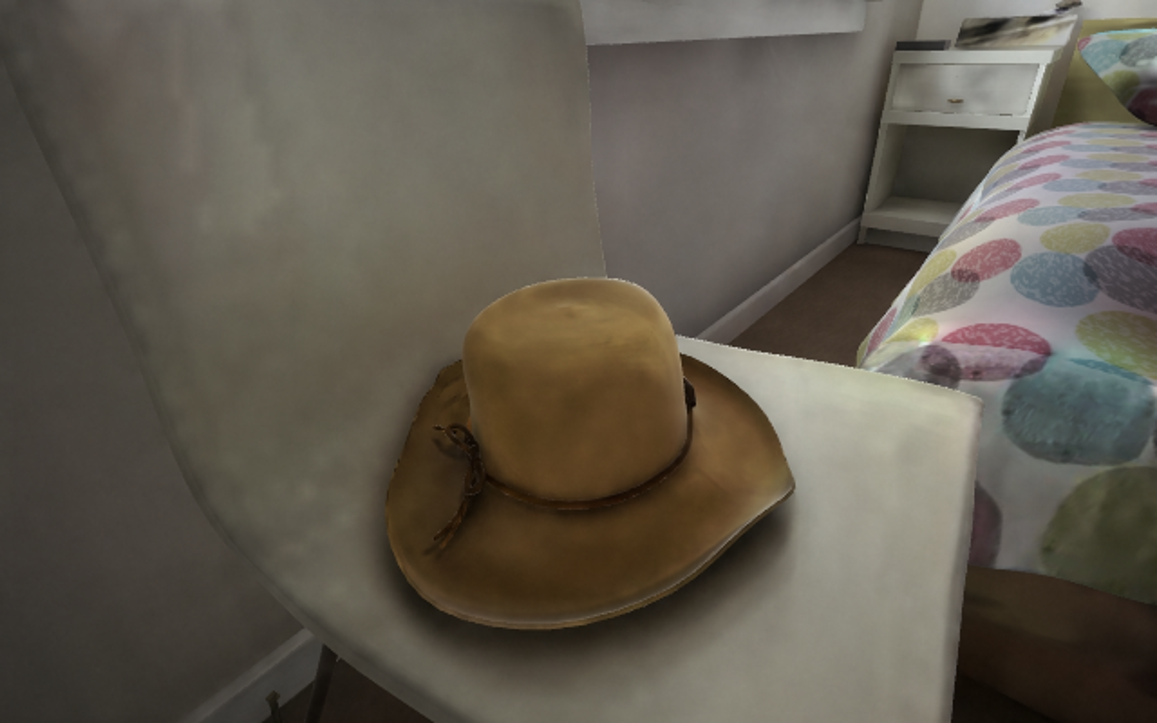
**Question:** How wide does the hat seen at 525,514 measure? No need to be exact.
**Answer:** approx. 24 centimeters

